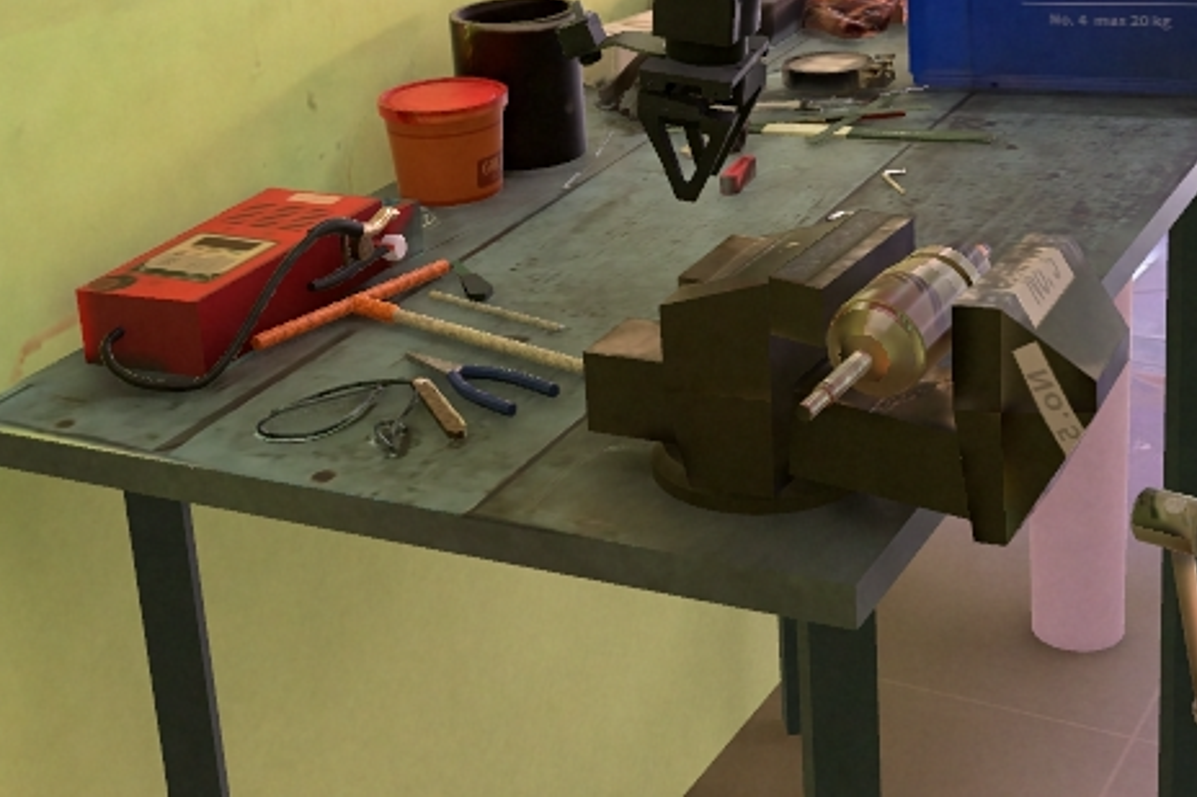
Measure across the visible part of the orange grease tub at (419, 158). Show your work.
True size ≈ 10.0 cm
Edge pixels: (392, 165), (502, 155)
Apparent size = √((502 - 392)² + (165 - 155)²) = 110 px
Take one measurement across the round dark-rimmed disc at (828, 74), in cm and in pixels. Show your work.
True size ≈ 11.1 cm
Edge pixels: (782, 74), (895, 74)
Apparent size = 895 - 782 = 113 px
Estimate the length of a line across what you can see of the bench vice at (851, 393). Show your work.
True size ≈ 17.4 cm
Edge pixels: (839, 500), (873, 212)
Apparent size = √((873 - 839)² + (500 - 212)²) = 290 px
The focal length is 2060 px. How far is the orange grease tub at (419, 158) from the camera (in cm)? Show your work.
Distance from the camera = focal length · true size / apparent size = 2060 · 10.0 / 110 = 187.3 cm
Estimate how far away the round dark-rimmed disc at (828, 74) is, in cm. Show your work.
Distance from the camera = focal length · true size / apparent size = 2060 · 11.1 / 113 = 202.4 cm
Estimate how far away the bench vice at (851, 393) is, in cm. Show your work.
Distance from the camera = focal length · true size / apparent size = 2060 · 17.4 / 290 = 123.6 cm
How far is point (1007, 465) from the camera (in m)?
1.110
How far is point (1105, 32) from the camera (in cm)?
197.9
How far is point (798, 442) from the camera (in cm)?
120.5
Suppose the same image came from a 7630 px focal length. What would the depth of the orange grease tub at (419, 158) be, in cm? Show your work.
Distance from the camera = focal length · true size / apparent size = 7630 · 10.0 / 110 = 693.6 cm
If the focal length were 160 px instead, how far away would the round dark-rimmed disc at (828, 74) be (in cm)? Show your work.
Distance from the camera = focal length · true size / apparent size = 160 · 11.1 / 113 = 15.7 cm
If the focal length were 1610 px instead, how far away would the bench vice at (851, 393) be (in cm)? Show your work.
Distance from the camera = focal length · true size / apparent size = 1610 · 17.4 / 290 = 96.6 cm
